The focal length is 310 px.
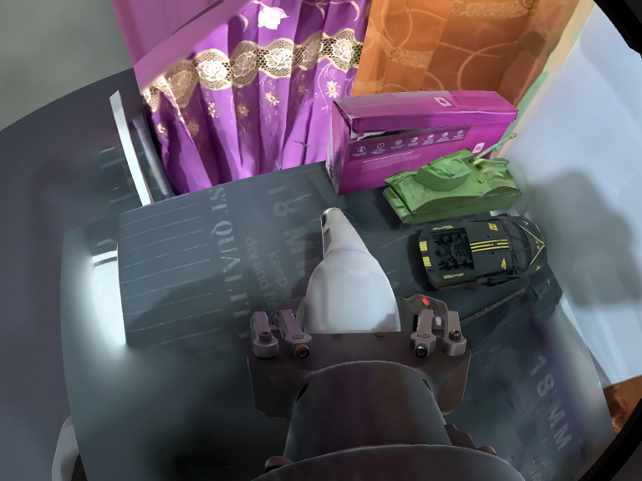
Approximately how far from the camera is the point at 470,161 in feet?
1.09

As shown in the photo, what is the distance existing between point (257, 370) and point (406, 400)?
2.48 inches

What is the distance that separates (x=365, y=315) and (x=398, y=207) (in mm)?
186

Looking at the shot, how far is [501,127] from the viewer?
1.161 feet

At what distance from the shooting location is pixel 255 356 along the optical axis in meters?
0.12

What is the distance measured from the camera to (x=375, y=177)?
1.241 feet

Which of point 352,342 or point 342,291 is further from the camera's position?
point 342,291

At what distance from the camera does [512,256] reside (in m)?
0.30

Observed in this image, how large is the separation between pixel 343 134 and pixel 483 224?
191 mm

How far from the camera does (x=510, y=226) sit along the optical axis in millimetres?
330

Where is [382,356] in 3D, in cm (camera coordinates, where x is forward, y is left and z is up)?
(11.5, -2.4, -4.6)

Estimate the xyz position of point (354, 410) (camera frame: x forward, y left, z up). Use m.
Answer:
(0.065, -0.008, -0.040)

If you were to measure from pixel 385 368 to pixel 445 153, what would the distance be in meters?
0.36

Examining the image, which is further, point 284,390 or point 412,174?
point 412,174

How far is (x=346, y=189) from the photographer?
38.3cm

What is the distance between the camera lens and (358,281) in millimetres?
197

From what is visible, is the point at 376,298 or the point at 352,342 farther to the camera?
the point at 376,298
